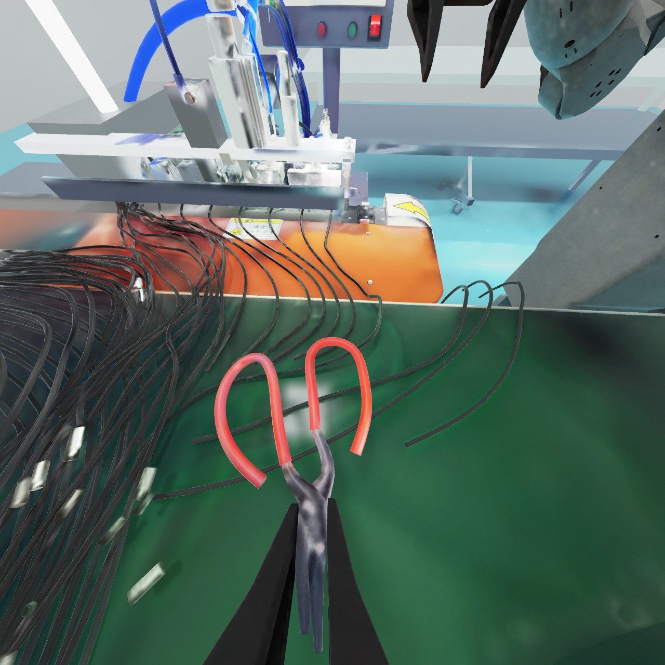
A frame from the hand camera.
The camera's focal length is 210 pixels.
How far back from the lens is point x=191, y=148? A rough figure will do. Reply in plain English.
The image puts point x=191, y=148 at a depth of 0.27m.
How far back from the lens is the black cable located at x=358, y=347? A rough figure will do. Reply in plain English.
The image puts the black cable located at x=358, y=347 at a depth of 0.19m.
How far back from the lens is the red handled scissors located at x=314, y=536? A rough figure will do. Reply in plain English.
The image puts the red handled scissors located at x=314, y=536 at a depth of 0.09m.
